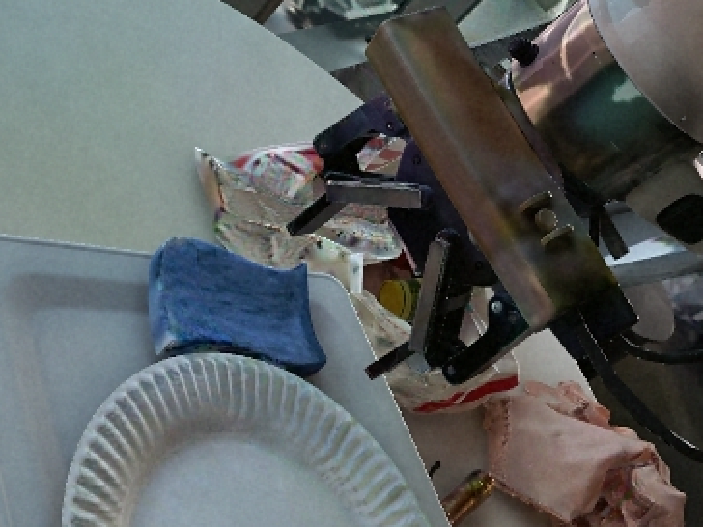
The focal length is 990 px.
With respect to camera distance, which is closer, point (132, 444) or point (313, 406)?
point (132, 444)

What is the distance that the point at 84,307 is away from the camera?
0.485 metres

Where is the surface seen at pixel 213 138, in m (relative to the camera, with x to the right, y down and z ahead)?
(-0.130, -0.118, 0.931)

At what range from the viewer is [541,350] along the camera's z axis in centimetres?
111.4

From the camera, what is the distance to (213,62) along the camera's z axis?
1.010 meters

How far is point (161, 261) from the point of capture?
1.648ft

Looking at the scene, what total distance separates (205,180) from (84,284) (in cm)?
38.6

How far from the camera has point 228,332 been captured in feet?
1.701

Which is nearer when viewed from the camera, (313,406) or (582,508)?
(313,406)

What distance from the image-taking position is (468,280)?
1.629 ft

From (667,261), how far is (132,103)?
0.927m

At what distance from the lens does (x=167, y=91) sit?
36.40 inches

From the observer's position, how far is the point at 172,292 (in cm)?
50.4

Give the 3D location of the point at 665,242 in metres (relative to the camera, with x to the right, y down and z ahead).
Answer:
(0.580, -0.040, 1.844)

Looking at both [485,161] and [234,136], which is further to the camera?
[234,136]

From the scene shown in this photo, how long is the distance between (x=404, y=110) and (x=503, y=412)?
1.909 ft

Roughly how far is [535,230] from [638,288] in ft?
6.681

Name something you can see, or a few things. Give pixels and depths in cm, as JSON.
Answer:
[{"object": "crumpled pink sheet", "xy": [539, 450], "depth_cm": 91.0}, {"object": "small bronze torch", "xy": [470, 502], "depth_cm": 82.2}, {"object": "blue kitchen sponge", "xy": [190, 292], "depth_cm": 51.4}]
